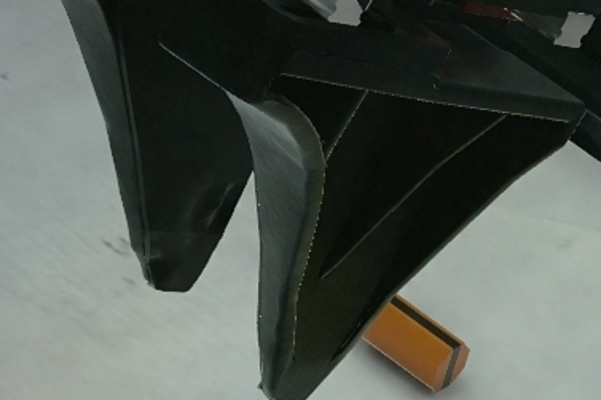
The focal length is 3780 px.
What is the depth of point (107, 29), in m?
0.673
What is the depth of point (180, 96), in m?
0.698
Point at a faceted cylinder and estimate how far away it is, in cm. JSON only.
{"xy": [408, 337], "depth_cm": 88.5}
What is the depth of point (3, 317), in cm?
87.4
